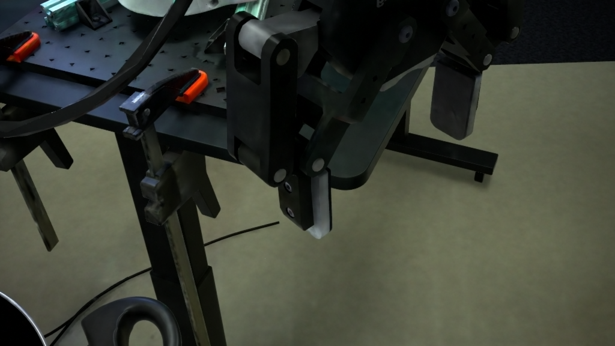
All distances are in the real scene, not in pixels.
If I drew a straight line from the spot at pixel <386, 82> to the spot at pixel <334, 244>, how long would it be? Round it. 1.6 m
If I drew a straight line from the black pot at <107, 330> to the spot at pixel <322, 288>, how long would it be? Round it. 1.3 m
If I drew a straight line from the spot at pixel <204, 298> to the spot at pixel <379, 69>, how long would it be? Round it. 0.8 m
